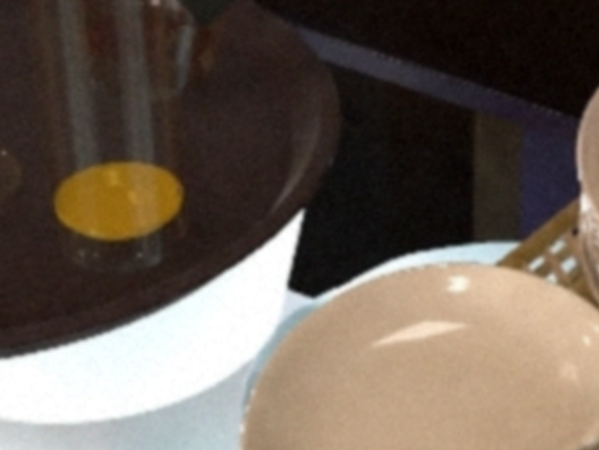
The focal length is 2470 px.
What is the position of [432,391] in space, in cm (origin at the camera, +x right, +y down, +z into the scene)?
(4.9, 6.2, 91.4)

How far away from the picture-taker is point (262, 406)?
35.20 inches

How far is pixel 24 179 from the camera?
1.130 metres

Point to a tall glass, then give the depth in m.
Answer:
(90, 74), 1.008 m

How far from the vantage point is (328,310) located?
3.079ft

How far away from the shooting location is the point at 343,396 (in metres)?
0.913

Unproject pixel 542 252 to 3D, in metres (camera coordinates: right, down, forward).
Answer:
(0.103, 0.012, 1.040)

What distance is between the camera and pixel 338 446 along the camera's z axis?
0.889m

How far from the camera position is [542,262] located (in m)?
1.042

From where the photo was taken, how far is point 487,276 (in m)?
0.954

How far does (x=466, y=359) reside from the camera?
3.047ft
